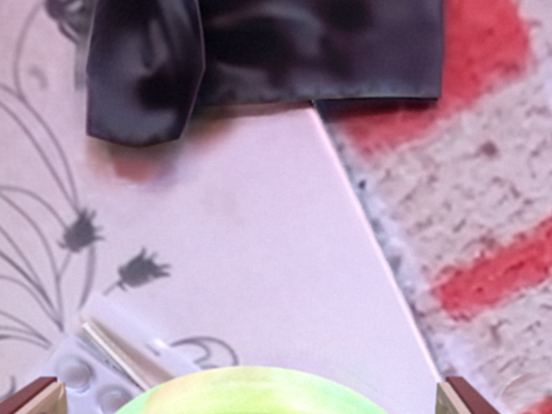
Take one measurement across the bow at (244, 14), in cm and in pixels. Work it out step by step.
Physical span ~ 12.2 cm
Opposite edges: (93, 14), (441, 14)
Span in the image = 441 - 93 = 348 px
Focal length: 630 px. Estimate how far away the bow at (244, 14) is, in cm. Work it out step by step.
Distance from the camera = focal length * physical span / span in the image = 630 * 12.2 / 348 = 22.1 cm
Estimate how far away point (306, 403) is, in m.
0.117
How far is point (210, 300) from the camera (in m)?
0.264
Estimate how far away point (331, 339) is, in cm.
27.0
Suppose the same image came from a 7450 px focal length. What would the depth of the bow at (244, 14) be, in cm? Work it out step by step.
Distance from the camera = focal length * physical span / span in the image = 7450 * 12.2 / 348 = 261.2 cm
